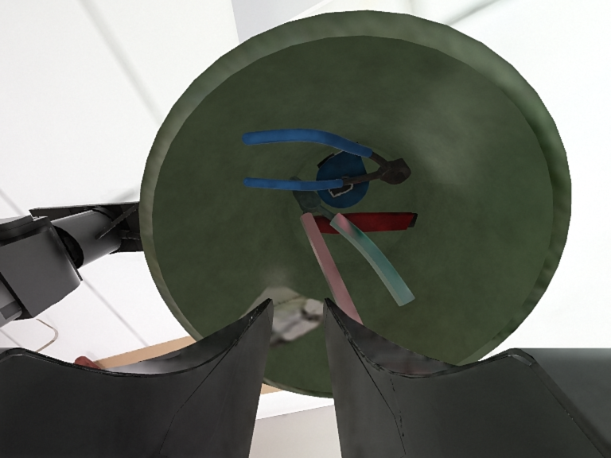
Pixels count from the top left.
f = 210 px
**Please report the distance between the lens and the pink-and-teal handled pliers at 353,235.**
23.3 cm

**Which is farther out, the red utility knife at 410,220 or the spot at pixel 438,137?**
The red utility knife at 410,220

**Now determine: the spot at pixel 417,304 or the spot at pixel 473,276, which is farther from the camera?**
The spot at pixel 417,304

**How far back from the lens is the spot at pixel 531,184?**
11.1 cm

